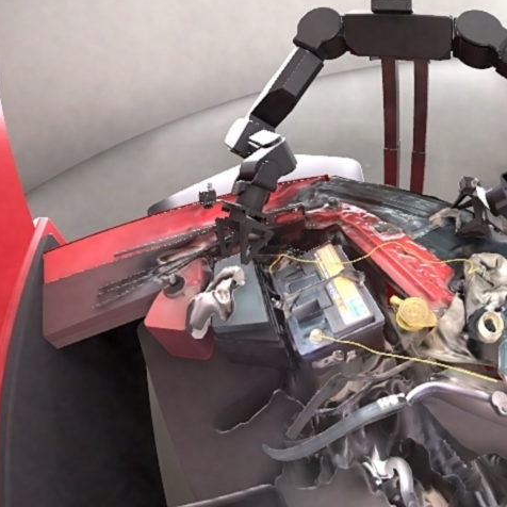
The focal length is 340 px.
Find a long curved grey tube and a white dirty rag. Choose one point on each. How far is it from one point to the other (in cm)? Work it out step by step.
Long curved grey tube: pixel (298, 421), depth ≈ 55.1 cm
White dirty rag: pixel (197, 309), depth ≈ 60.1 cm
Gap in the image plane ≈ 26.7 cm
Depth gap = 60.1 - 55.1 = 5.0 cm
Distance = √(gap in the image plane² + depth gap²) = √(26.7² + 5.0²) = 27.2 cm
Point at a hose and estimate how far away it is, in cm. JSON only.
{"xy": [360, 419], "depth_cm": 51.8}
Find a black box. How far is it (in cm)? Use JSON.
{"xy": [277, 350], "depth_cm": 62.8}
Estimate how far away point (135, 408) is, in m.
1.020
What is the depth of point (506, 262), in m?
0.572
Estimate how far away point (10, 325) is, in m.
0.615
